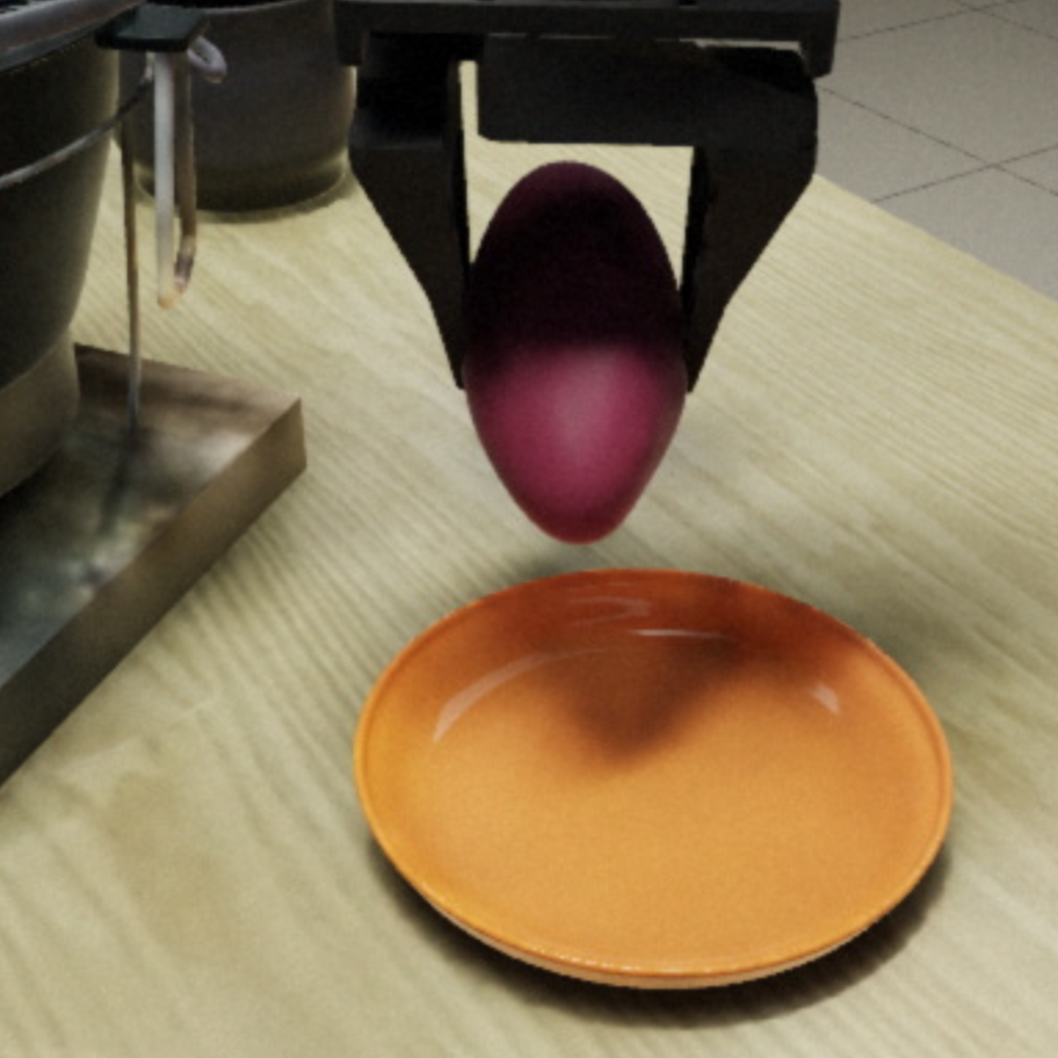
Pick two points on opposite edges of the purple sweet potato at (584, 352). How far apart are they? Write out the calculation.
True size ~ 5.1 cm
Opposite edges: (467, 352), (682, 352)
Size in the image = 682 - 467 = 215 px
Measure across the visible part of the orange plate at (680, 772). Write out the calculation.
True size ~ 15.1 cm
Opposite edges: (353, 778), (953, 778)
Size in the image = 953 - 353 = 600 px
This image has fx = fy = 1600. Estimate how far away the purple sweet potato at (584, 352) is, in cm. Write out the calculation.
Distance from the camera = focal length * true size / size in the image = 1600 * 5.1 / 215 = 38.0 cm
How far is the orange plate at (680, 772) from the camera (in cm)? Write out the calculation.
Distance from the camera = focal length * true size / size in the image = 1600 * 15.1 / 600 = 40.3 cm
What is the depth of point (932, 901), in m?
0.394
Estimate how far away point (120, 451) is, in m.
0.488
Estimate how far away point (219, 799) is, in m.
0.414
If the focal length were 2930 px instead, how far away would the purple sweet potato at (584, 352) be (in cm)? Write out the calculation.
Distance from the camera = focal length * true size / size in the image = 2930 * 5.1 / 215 = 69.5 cm
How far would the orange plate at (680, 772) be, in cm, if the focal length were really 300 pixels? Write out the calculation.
Distance from the camera = focal length * true size / size in the image = 300 * 15.1 / 600 = 7.5 cm
